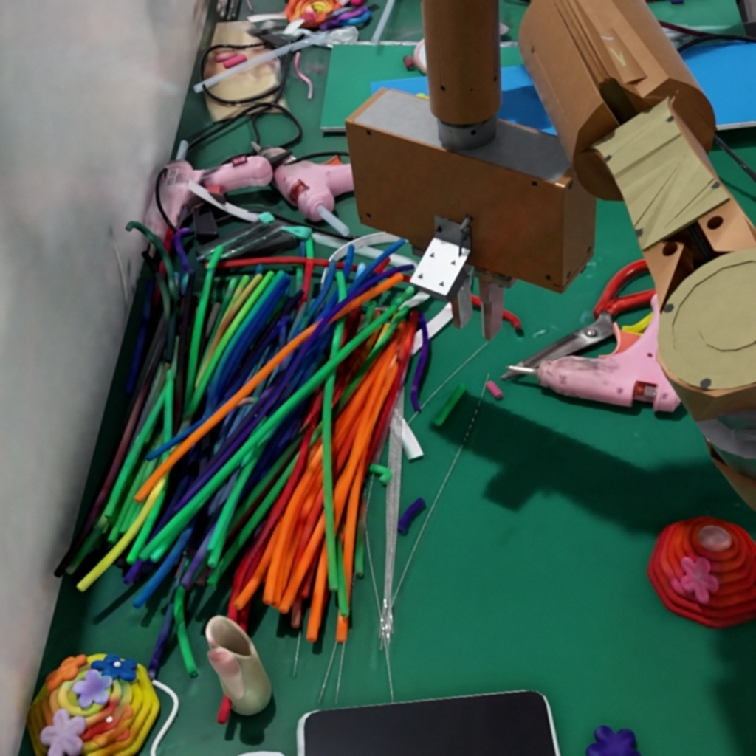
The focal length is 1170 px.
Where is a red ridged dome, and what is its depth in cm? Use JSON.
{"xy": [714, 577], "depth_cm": 74.5}
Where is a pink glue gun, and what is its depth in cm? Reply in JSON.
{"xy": [638, 382], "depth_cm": 88.5}
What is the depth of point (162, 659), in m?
0.769
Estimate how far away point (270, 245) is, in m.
1.047
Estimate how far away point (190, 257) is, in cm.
106.0
